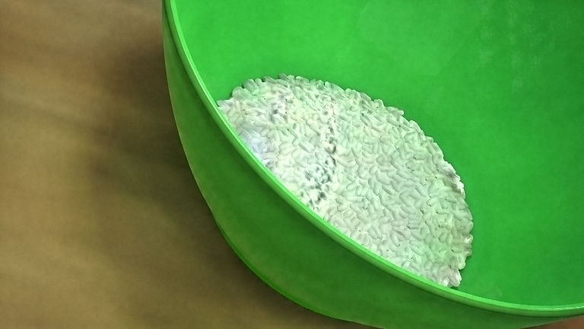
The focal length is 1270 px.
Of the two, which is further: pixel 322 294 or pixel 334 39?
pixel 334 39

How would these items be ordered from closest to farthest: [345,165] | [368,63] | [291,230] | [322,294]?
[291,230], [322,294], [345,165], [368,63]

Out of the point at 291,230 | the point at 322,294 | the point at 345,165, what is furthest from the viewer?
the point at 345,165

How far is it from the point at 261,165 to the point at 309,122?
105 millimetres

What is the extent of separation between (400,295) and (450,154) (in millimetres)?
125

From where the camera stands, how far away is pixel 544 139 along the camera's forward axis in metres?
0.396

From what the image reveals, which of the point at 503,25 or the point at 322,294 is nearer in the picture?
the point at 322,294

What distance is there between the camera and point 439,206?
39.1cm

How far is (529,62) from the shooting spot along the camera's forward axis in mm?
403

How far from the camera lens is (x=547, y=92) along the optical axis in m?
0.399

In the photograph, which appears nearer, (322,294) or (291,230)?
(291,230)

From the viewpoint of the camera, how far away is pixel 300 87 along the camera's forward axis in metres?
0.399

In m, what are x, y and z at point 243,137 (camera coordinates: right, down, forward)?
(-0.014, -0.008, 0.373)

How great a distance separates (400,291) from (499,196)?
0.116 meters

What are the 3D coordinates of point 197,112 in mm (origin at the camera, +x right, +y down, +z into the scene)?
(-22, -12, 297)

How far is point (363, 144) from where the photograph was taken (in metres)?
0.393

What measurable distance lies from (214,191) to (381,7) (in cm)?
11.8

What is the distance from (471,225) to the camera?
15.47 inches

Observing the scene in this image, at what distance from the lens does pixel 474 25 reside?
407mm

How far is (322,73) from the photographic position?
1.341ft

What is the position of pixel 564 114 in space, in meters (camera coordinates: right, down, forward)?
(0.085, -0.015, 0.395)

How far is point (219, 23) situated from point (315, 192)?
5.7cm
